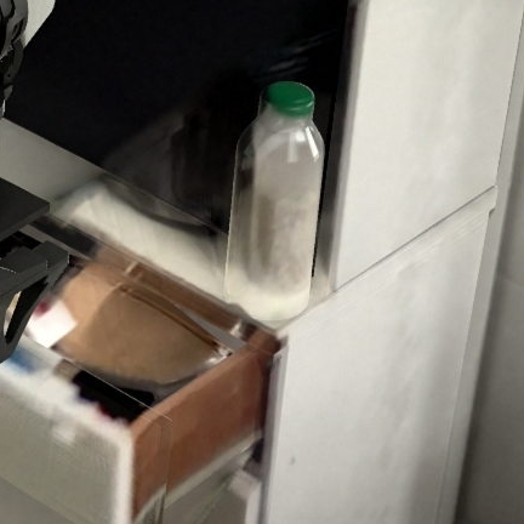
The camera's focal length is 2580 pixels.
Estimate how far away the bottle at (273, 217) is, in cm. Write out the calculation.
Real size ≈ 21.8 cm
Edge pixels: (262, 320), (288, 81)
Size in pixels = √((288 - 262)² + (320 - 81)²) = 240 px
Depth = focal length · real size / size in pixels = 2580 · 21.8 / 240 = 234.3 cm
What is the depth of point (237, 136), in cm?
229.7
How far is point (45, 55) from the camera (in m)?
2.42
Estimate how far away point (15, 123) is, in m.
2.50
